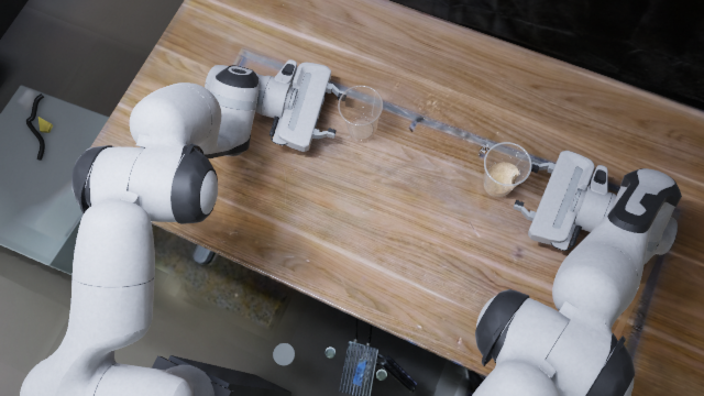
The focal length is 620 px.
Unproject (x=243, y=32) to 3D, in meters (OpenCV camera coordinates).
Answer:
(-0.266, -0.407, 1.515)

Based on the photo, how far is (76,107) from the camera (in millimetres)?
2105

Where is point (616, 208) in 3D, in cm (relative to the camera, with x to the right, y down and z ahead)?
(41.9, 1.7, 97.5)

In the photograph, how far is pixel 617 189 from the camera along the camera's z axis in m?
1.336

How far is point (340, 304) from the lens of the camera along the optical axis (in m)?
1.290

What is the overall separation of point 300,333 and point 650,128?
1.297m

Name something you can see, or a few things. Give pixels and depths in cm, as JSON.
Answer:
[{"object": "clear cup", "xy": [514, 150], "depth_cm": 126.3}]

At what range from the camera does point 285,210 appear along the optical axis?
1.362 meters

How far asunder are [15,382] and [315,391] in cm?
104.2

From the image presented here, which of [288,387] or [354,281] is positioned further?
[288,387]

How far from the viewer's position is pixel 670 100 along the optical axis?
1396 mm

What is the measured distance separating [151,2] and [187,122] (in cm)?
189.7

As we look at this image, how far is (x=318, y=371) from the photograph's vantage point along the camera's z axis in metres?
2.093

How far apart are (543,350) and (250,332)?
1.488 metres

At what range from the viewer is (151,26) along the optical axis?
8.435ft

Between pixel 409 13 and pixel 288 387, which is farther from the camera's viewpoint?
pixel 288 387

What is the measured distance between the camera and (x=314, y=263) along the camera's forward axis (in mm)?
1320

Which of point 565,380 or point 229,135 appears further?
point 229,135
